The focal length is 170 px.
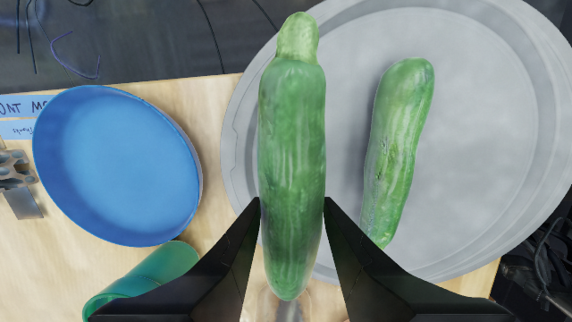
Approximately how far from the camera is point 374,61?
0.16m

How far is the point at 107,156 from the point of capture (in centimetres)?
19.8

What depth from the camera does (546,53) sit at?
142mm

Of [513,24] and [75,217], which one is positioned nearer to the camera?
[513,24]

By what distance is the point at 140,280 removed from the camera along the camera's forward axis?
16.2 centimetres

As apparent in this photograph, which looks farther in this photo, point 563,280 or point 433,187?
point 563,280

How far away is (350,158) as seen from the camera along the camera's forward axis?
18.4 cm

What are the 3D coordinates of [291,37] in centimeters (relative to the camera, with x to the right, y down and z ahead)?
(0.3, -5.8, 7.9)

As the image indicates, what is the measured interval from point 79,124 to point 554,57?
0.47m

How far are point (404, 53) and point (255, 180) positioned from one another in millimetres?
194

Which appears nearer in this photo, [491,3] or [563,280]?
[491,3]

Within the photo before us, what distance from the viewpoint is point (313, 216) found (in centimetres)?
10.4

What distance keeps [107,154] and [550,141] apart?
0.47m

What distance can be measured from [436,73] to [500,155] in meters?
0.11

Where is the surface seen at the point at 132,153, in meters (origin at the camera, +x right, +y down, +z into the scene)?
(-0.178, -0.009, 0.195)

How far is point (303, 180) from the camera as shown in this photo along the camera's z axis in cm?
9.1

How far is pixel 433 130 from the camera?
171mm
